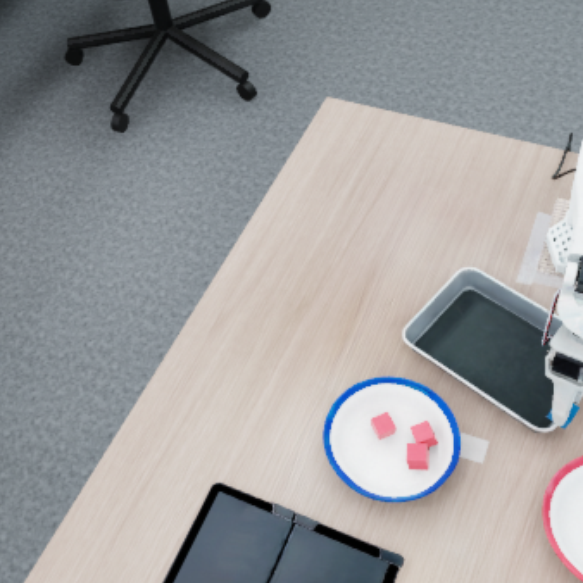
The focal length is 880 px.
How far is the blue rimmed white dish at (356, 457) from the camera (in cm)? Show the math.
Real size ≈ 14.3 cm
Edge pixels: (322, 438), (460, 438)
Size in the image = 460 − 322 = 138 px
Depth = focal length × real size / size in the image = 880 × 14.3 / 138 = 91.2 cm
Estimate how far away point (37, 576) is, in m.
0.951
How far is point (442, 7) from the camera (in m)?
2.546
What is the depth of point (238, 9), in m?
2.611
